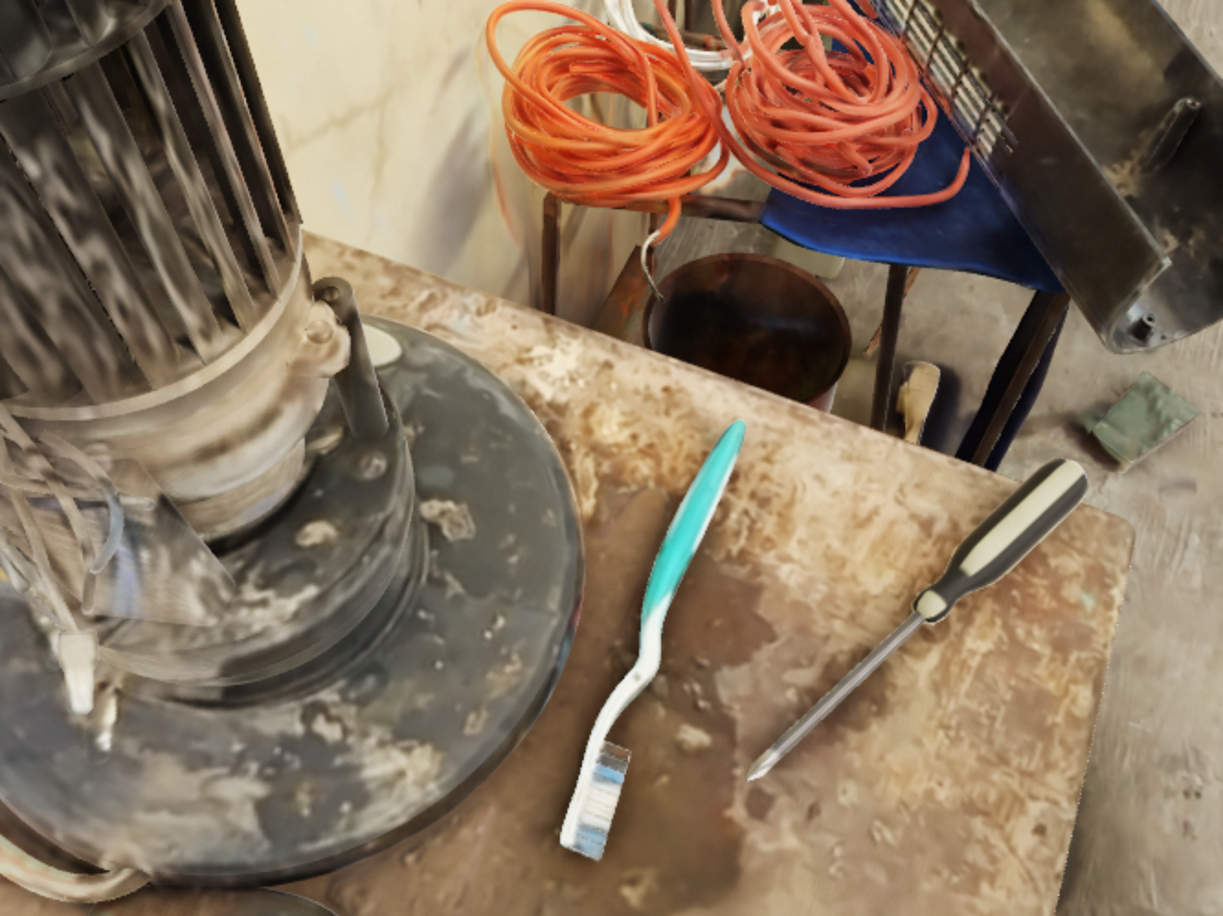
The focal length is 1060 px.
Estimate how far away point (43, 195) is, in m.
0.181
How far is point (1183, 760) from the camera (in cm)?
116.9
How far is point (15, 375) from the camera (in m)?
0.223
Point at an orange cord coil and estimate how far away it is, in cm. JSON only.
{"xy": [570, 70], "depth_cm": 77.0}
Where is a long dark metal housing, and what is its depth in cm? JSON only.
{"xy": [1106, 156], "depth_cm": 72.8}
